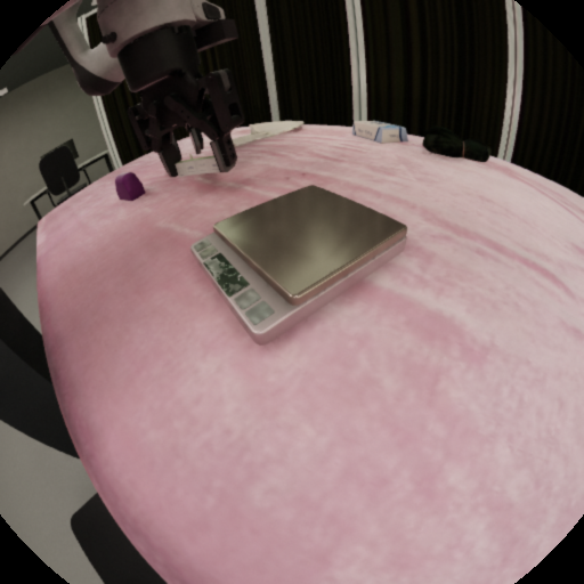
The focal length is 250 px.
(1) How far off is the kitchen scale at (285, 266) from the purple block at (127, 189)?
[a] 33.2 centimetres
[b] 22.5 centimetres
[c] 15.2 centimetres
Solution: [a]
(2) Which one is less deep in the scene, the kitchen scale at (285, 266) or the purple block at (127, 189)?
[a] the purple block
[b] the kitchen scale
Solution: [b]
(3) How far away from the viewer does the spot at (323, 289) sit?
[a] 12.1 centimetres
[b] 7.8 centimetres
[c] 5.0 centimetres
[d] 3.2 centimetres
Solution: [a]
(4) How far off is the spot at (196, 160) from whoever took this picture?
[a] 70.9 centimetres
[b] 41.7 centimetres
[c] 24.5 centimetres
[d] 120.8 centimetres
Solution: [c]
(5) Please estimate how far the spot at (168, 114) lies from the spot at (243, 314).
[a] 22.4 centimetres
[b] 14.8 centimetres
[c] 34.0 centimetres
Solution: [a]
